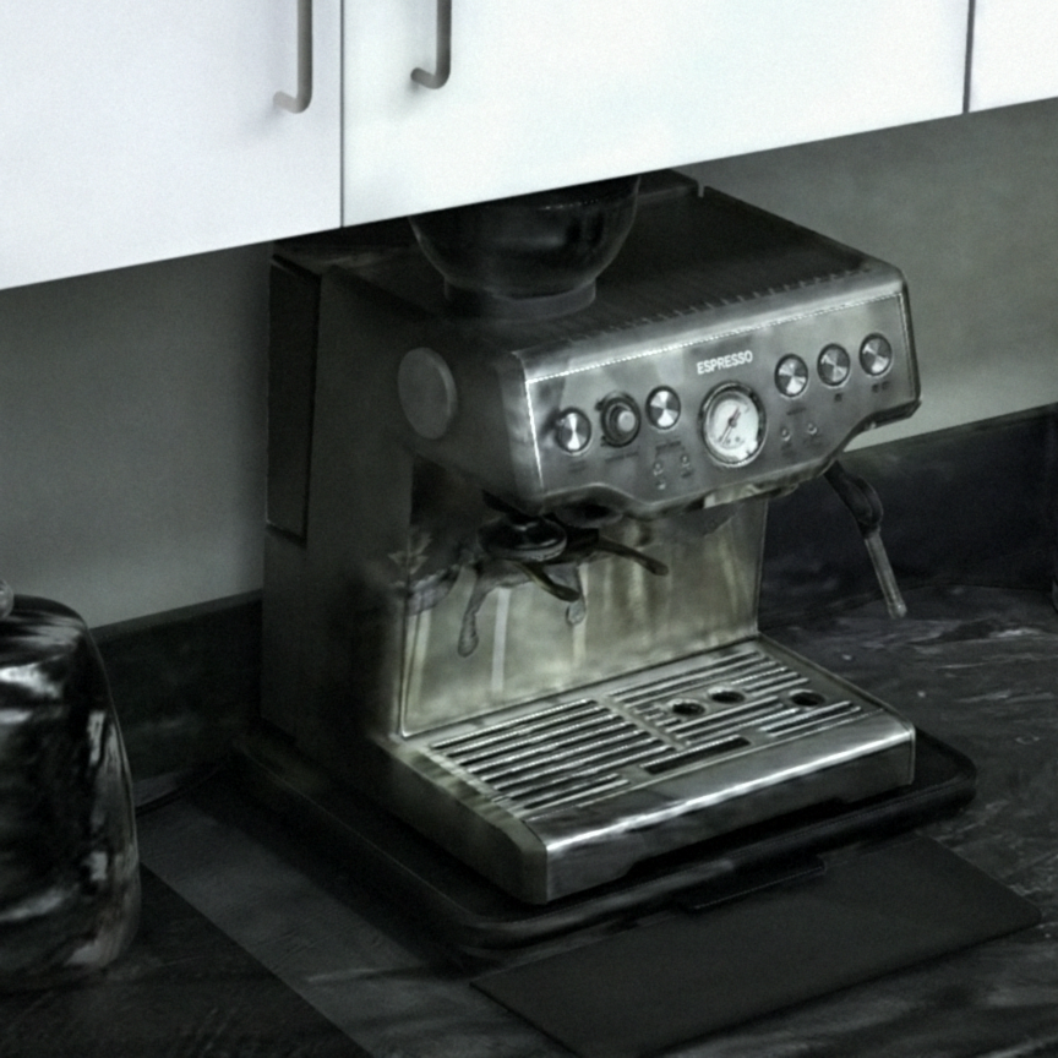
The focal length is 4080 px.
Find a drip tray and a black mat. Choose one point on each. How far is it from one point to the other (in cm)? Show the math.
Drip tray: at (768, 775), depth ≈ 240.1 cm
Black mat: at (625, 982), depth ≈ 229.9 cm
Difference in the image plane ≈ 13.7 cm
Depth difference = 240.1 - 229.9 = 10.2 cm
Total distance = √(difference in the image plane² + depth difference²) = √(13.7² + 10.2²) = 17.1 cm
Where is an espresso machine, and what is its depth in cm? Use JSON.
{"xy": [698, 371], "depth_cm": 230.5}
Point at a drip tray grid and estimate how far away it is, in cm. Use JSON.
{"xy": [752, 704], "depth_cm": 248.5}
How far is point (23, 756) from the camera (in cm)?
223.9
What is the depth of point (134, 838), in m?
2.32
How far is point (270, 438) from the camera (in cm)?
245.7
